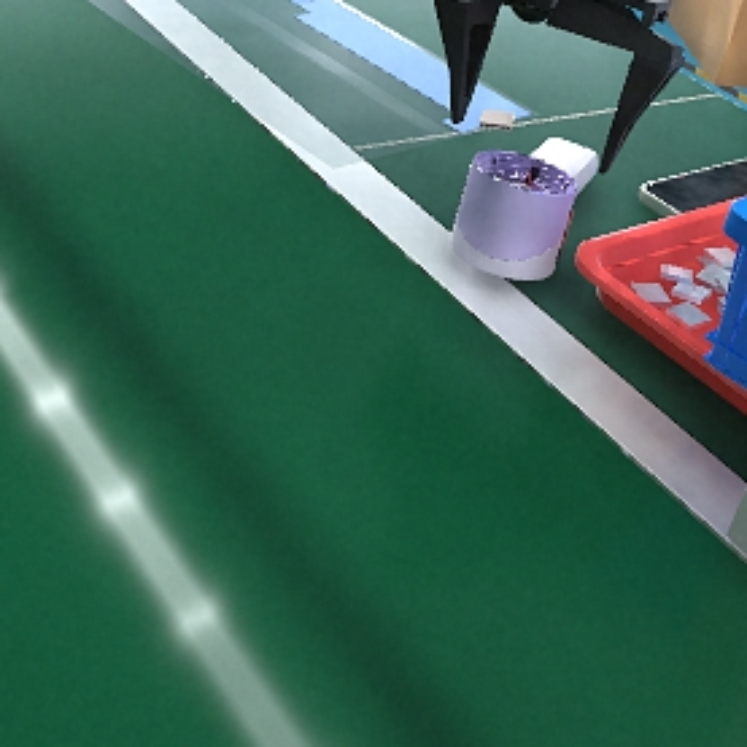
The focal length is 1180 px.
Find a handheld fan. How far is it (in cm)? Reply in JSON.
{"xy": [508, 235], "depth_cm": 68.0}
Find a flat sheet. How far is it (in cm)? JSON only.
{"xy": [381, 87], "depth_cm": 90.5}
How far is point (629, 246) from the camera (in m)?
0.722
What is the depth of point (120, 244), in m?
0.654
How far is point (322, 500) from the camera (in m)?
0.519
